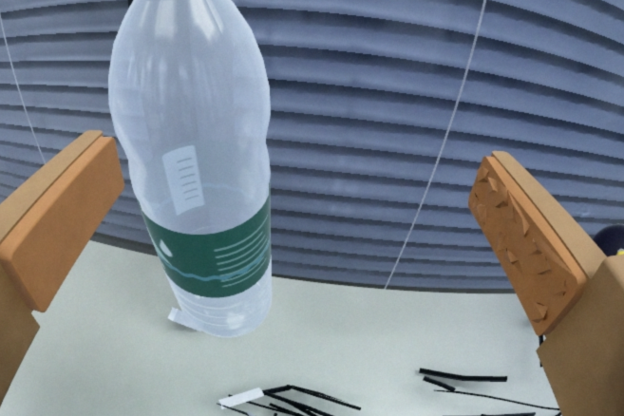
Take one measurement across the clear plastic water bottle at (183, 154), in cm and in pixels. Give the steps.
Physical span ≈ 5.3 cm
Opposite edges: (128, 160), (266, 146)
Apparent span = √((266 - 128)² + (160 - 146)²) = 139 px
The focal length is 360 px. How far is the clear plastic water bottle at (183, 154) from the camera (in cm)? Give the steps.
Depth = focal length × physical span / apparent span = 360 × 5.3 / 139 = 13.7 cm
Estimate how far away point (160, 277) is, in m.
0.240
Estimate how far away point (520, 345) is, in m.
0.202
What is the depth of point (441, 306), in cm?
23.4
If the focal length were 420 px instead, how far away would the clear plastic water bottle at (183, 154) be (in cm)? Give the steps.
Depth = focal length × physical span / apparent span = 420 × 5.3 / 139 = 16.0 cm
